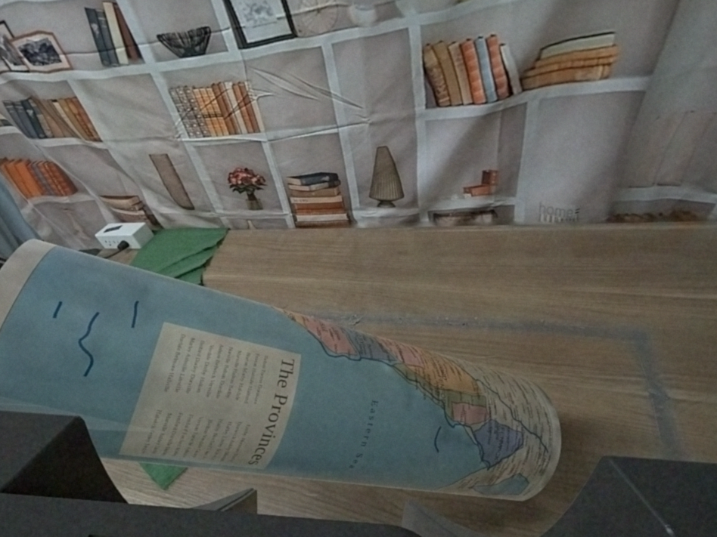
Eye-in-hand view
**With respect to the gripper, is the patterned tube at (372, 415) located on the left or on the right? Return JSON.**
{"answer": "right"}

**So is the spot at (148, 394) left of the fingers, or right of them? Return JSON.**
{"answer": "left"}

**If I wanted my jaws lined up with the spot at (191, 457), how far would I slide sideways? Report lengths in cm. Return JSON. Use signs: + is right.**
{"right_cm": -9.1}

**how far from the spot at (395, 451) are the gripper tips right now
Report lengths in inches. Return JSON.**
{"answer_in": 6.6}

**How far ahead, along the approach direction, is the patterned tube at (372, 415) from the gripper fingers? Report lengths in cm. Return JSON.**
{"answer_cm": 12.9}

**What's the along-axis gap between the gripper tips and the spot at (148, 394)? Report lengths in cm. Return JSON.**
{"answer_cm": 7.8}

